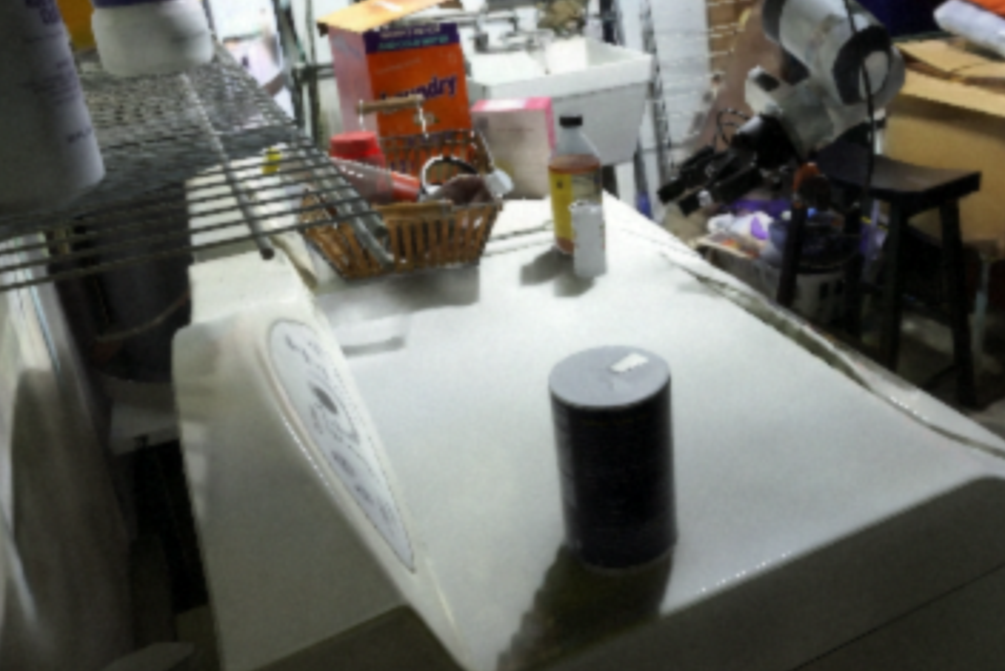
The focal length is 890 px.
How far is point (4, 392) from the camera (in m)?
1.128
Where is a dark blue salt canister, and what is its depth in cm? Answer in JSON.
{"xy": [629, 472], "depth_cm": 59.2}
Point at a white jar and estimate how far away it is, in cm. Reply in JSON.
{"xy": [175, 24], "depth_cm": 83.7}
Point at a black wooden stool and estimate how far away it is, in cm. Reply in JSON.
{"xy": [915, 198], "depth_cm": 204.8}
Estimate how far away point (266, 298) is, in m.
0.920
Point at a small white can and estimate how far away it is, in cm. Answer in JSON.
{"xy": [581, 224], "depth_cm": 108.9}
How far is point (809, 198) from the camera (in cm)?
113.6
